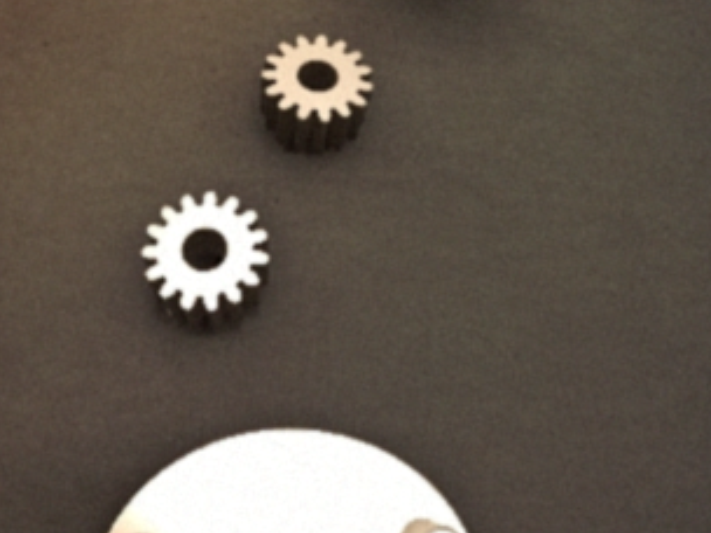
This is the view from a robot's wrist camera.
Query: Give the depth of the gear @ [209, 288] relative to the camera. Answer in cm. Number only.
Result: 18.5
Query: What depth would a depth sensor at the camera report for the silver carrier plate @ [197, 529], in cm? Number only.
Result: 17.5
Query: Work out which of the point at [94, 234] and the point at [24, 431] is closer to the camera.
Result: point at [24, 431]
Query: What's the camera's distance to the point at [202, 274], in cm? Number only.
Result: 18.6
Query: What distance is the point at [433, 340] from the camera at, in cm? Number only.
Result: 21.7
